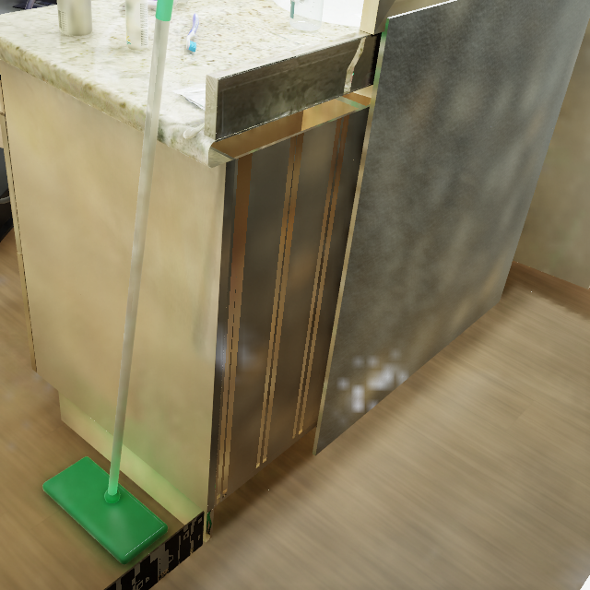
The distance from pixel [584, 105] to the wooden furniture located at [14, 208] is 1.48 m.
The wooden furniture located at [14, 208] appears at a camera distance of 1.43 m.
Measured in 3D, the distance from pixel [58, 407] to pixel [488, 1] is 1.20 m.
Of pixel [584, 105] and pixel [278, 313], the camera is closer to pixel [278, 313].
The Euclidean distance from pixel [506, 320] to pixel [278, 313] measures 1.05 m.
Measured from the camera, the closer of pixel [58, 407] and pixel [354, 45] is pixel [354, 45].
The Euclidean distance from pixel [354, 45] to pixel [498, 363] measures 1.12 m.
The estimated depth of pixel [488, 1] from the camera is 1.34 m.
